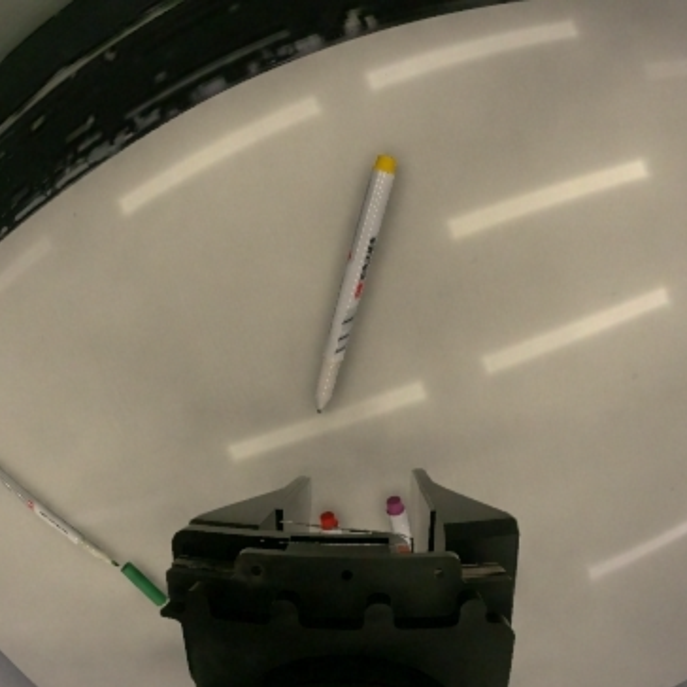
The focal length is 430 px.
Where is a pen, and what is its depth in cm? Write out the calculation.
Location: (329, 370)
Edge pixels: (316, 407), (387, 156)
Size in the image = √((387 - 316)² + (407 - 156)²) = 261 px
Physical size ≈ 12.7 cm
Distance = focal length · physical size / size in the image = 430 · 12.7 / 261 = 20.9 cm
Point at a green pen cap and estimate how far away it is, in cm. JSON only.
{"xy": [144, 587], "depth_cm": 26.4}
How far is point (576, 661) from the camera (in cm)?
30.5
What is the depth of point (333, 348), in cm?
20.7
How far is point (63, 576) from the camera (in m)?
0.284
